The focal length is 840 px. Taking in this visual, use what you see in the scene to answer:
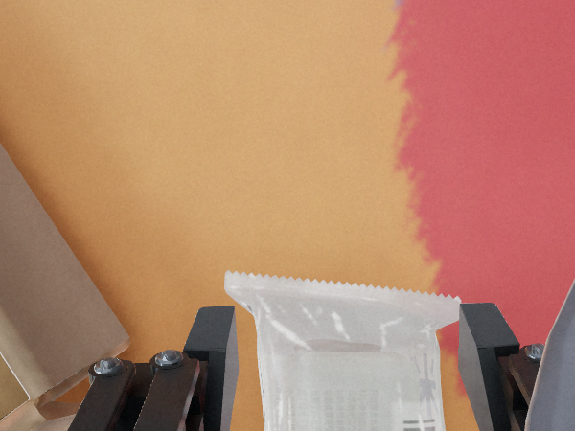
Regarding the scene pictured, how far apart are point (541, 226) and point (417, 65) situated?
64 mm

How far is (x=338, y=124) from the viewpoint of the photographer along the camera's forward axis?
263 millimetres

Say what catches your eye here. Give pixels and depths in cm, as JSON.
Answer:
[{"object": "clear snack packet", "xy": [363, 375], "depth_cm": 23.1}]

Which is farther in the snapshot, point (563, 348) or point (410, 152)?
point (410, 152)

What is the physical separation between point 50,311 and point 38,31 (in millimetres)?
115

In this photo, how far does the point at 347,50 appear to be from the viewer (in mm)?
264

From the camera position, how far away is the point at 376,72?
0.865 feet

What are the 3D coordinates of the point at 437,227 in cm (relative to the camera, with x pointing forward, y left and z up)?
(26.1, -4.7, -0.4)

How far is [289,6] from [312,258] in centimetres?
8.0

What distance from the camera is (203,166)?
0.861ft

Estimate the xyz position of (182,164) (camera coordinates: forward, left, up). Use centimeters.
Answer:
(26.3, 3.3, 1.6)

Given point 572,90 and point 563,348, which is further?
point 572,90

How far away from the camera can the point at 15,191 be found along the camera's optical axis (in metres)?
0.220

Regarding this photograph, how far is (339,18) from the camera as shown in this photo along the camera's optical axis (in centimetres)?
26.5

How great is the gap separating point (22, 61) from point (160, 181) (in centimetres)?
5.7

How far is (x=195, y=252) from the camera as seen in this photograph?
26.1cm

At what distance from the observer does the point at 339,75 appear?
264mm
